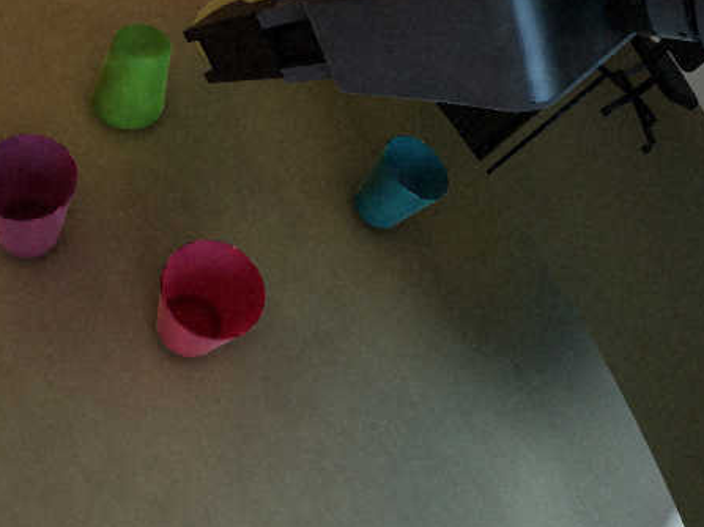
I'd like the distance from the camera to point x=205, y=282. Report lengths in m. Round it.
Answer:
about 0.42 m
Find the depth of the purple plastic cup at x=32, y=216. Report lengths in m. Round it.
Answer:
about 0.40 m
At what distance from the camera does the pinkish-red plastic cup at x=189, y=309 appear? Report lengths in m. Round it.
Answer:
about 0.44 m
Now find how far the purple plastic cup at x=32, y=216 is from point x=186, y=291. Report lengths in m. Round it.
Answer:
about 0.15 m
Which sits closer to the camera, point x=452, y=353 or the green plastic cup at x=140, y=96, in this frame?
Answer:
the green plastic cup at x=140, y=96
